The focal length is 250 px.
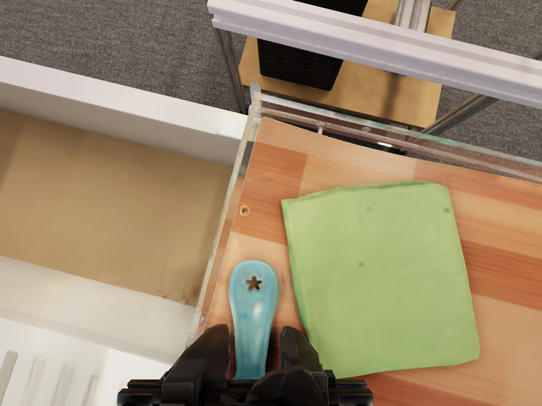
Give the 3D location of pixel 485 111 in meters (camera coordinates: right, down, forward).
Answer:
(0.605, -0.259, 0.707)

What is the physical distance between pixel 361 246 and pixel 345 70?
0.516 metres

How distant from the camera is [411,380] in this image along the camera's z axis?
14.6cm

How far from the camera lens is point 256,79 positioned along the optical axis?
21.42 inches

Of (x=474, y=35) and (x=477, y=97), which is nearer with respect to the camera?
(x=477, y=97)

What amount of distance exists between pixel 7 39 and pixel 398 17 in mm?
1087

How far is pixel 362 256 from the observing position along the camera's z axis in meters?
0.149

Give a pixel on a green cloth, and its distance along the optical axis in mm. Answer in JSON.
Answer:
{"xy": [374, 286], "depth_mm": 147}

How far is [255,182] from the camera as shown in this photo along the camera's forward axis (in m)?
0.159

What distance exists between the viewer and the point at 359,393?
0.312ft

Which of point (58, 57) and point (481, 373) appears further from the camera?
point (58, 57)

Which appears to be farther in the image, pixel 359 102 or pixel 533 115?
pixel 533 115

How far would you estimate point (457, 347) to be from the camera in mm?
143

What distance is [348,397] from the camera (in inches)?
3.72

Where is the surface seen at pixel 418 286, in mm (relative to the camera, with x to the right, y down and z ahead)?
(86, 49, 147)

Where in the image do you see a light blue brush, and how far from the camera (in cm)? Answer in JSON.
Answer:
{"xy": [251, 340], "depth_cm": 14.0}

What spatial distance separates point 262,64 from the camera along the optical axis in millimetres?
501

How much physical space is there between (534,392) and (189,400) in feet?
0.634
